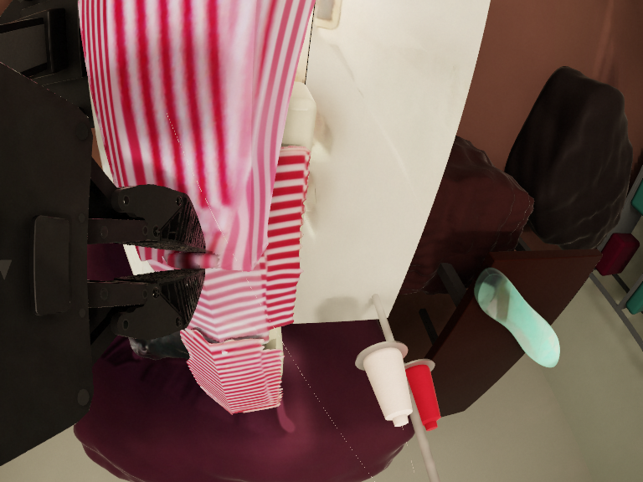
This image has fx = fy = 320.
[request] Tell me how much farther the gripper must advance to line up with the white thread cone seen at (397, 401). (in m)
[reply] 0.260 m more.
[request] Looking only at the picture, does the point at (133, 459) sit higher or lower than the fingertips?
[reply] In the picture, the point at (133, 459) appears lower than the fingertips.
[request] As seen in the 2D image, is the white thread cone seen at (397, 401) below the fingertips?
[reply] Yes.
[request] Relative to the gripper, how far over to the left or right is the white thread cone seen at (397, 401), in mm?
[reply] It comes to 174 mm to the right.
